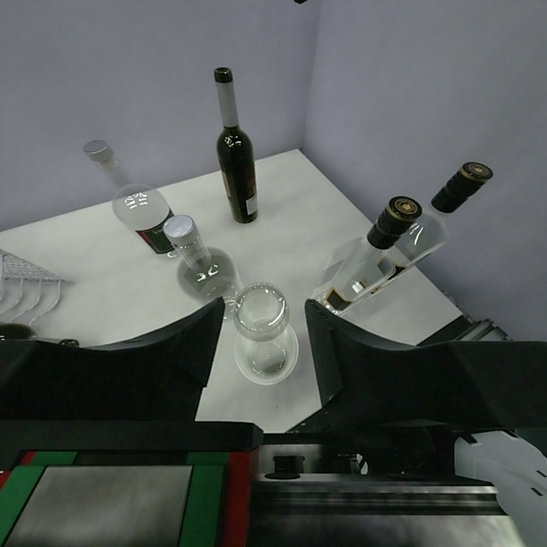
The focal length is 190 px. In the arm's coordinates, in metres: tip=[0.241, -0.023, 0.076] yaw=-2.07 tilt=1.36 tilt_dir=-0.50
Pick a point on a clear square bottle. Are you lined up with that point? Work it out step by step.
Clear square bottle: pixel (352, 283)
Where the gripper would land if lowered straight down: (266, 313)
Error right in the image ≈ 0.103 m
Error up in the image ≈ 0.048 m
Image right, in the arm's axes = (cos(yaw), sin(yaw)) = (cos(-2.07), sin(-2.07)) = (-0.479, -0.878)
Image up, in the arm's axes = (-sin(yaw), cos(yaw)) = (0.878, -0.479)
Move = error right × image right + error up × image up = 0.103 × (-0.479, -0.878) + 0.048 × (0.878, -0.479) = (-0.007, -0.113) m
Target = tip + move = (0.241, -0.023) + (-0.007, -0.113) = (0.234, -0.136) m
Length of the move = √((-0.007)² + (-0.113)²) = 0.113 m
Lined up (within 0.02 m)? 0.113 ≥ 0.02, so no
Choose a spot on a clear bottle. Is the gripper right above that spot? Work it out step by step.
Clear bottle: pixel (134, 213)
Where the gripper would land if lowered straight down: (266, 313)
Error right in the image ≈ -0.240 m
Error up in the image ≈ 0.202 m
Image right, in the arm's axes = (cos(yaw), sin(yaw)) = (cos(-2.07), sin(-2.07)) = (-0.479, -0.878)
Image up, in the arm's axes = (-sin(yaw), cos(yaw)) = (0.878, -0.479)
Move = error right × image right + error up × image up = -0.240 × (-0.479, -0.878) + 0.202 × (0.878, -0.479) = (0.292, 0.114) m
Target = tip + move = (0.241, -0.023) + (0.292, 0.114) = (0.533, 0.091) m
Length of the move = √(0.292² + 0.114²) = 0.313 m
Lined up (within 0.02 m)? 0.313 ≥ 0.02, so no
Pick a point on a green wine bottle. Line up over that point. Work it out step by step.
Green wine bottle: pixel (230, 152)
Where the gripper would land if lowered straight down: (266, 313)
Error right in the image ≈ -0.074 m
Error up in the image ≈ 0.317 m
Image right, in the arm's axes = (cos(yaw), sin(yaw)) = (cos(-2.07), sin(-2.07)) = (-0.479, -0.878)
Image up, in the arm's axes = (-sin(yaw), cos(yaw)) = (0.878, -0.479)
Move = error right × image right + error up × image up = -0.074 × (-0.479, -0.878) + 0.317 × (0.878, -0.479) = (0.314, -0.087) m
Target = tip + move = (0.241, -0.023) + (0.314, -0.087) = (0.555, -0.110) m
Length of the move = √(0.314² + (-0.087)²) = 0.326 m
Lined up already (within 0.02 m)? 0.326 ≥ 0.02, so no
